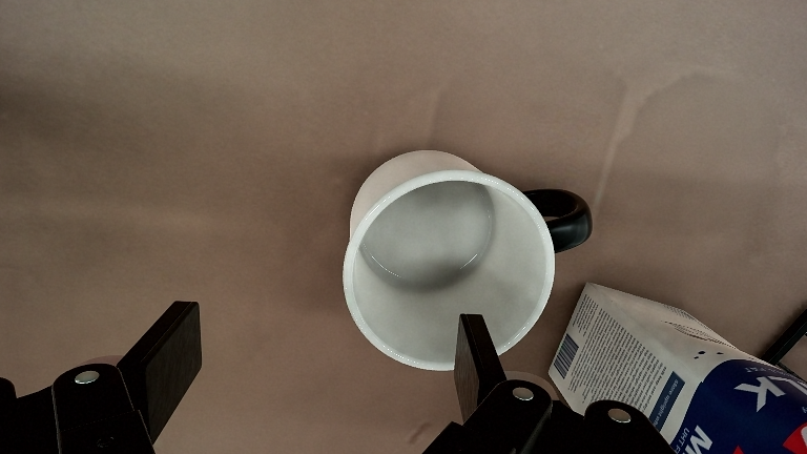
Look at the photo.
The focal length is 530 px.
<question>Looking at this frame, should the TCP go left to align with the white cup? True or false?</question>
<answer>False</answer>
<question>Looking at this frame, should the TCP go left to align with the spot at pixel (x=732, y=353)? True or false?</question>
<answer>False</answer>
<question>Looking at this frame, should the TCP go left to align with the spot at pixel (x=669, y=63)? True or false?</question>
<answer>False</answer>
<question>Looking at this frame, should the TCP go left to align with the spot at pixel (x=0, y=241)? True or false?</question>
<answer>True</answer>
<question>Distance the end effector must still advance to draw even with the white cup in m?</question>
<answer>0.152 m</answer>
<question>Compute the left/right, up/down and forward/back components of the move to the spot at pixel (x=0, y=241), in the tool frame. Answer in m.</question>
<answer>Left by 0.200 m, down by 0.016 m and forward by 0.139 m</answer>
